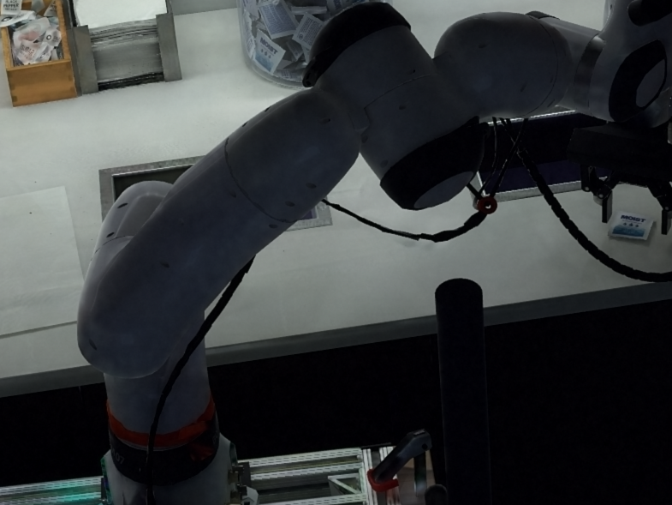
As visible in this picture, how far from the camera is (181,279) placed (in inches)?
90.05

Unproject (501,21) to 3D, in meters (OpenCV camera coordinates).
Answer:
(0.166, -0.232, 2.292)

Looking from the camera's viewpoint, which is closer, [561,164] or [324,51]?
[324,51]

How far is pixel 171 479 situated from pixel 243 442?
380 mm

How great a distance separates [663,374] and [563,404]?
130mm

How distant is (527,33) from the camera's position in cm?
230.8

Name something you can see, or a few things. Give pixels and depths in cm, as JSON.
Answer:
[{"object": "metal napkin holder", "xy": [87, 63], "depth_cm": 313.7}]

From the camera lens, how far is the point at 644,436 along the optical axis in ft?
9.60

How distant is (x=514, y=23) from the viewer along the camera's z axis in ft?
7.55

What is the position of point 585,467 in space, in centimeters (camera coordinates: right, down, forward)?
(32.1, 27.7, 294.4)

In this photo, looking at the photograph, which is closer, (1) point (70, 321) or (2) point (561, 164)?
(1) point (70, 321)

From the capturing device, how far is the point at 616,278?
2.77 m

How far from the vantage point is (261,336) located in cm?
273.4

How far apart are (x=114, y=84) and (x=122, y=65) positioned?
1.40 inches

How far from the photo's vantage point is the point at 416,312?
2.75m

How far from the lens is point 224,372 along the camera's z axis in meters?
2.76

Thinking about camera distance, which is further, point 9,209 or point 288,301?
point 9,209

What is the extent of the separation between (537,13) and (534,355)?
0.45 metres
